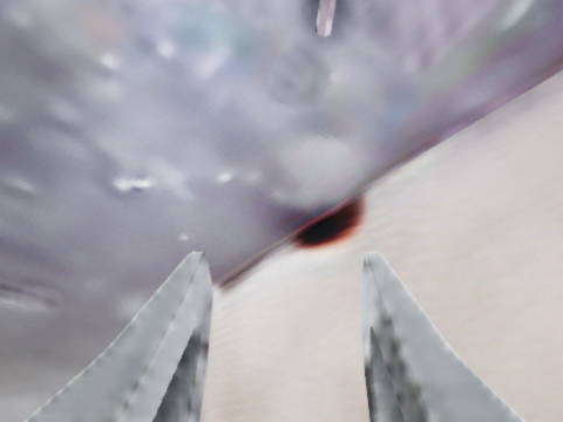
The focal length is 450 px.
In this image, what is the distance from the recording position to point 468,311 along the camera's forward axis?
0.538 feet

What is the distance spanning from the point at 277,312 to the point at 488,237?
0.116m

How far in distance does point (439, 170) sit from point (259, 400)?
139mm

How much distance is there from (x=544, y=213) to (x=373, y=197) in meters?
0.087

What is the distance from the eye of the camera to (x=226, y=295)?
0.918 ft

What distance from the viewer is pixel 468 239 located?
17.9cm

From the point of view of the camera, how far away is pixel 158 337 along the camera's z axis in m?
0.068

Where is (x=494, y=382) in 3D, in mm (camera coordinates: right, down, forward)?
(70, 56, 146)

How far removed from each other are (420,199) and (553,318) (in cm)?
7.9

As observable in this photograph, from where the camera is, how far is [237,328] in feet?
0.846

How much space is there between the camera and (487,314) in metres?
0.158

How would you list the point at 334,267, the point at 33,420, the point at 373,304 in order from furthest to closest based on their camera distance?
the point at 334,267
the point at 373,304
the point at 33,420

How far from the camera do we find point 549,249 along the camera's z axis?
154 mm

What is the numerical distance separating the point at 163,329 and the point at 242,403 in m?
0.176

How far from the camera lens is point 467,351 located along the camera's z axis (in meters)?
0.157

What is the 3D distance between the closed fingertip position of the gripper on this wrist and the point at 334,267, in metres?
0.133

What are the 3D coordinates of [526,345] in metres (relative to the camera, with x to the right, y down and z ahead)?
(0.080, 0.044, 0.145)

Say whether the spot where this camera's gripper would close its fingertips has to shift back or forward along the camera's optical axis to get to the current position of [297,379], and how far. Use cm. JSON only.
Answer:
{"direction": "forward", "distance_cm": 10.8}

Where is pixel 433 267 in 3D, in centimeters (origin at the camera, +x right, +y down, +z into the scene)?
(6.2, 2.3, 18.4)

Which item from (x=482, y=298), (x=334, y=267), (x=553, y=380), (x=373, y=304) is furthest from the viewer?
(x=334, y=267)

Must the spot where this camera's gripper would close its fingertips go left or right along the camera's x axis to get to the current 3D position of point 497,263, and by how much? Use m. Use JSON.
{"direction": "right", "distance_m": 0.079}

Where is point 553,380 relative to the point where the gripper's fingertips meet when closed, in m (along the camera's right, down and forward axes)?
(0.081, 0.038, 0.035)

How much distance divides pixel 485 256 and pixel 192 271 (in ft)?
0.413

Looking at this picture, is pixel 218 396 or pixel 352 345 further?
pixel 218 396

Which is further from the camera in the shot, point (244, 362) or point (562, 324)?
point (244, 362)

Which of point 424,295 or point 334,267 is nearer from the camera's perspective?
point 424,295

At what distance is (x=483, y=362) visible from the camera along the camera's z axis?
0.151 meters
